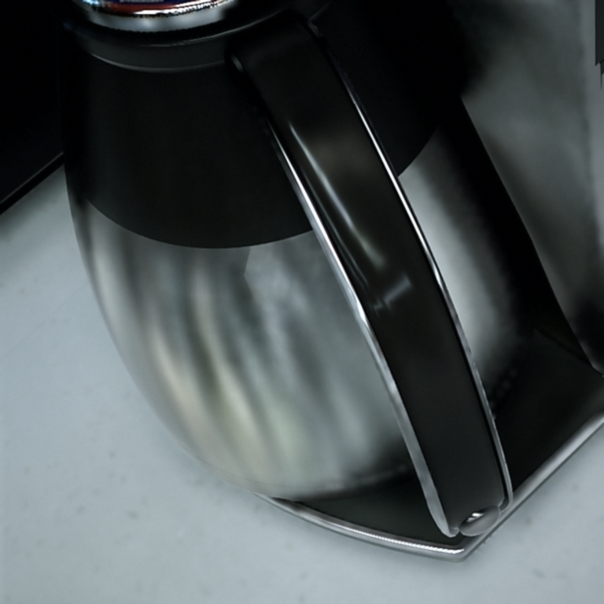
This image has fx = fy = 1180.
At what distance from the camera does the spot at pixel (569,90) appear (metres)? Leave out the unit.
0.271
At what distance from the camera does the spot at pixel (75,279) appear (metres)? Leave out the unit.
0.508
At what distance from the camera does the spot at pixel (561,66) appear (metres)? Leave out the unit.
0.265
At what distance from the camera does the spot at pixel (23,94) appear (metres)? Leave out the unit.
0.482
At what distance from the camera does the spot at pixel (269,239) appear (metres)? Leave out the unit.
0.313
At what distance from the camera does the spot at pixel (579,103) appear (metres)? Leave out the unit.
0.272
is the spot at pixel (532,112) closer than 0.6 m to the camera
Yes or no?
yes
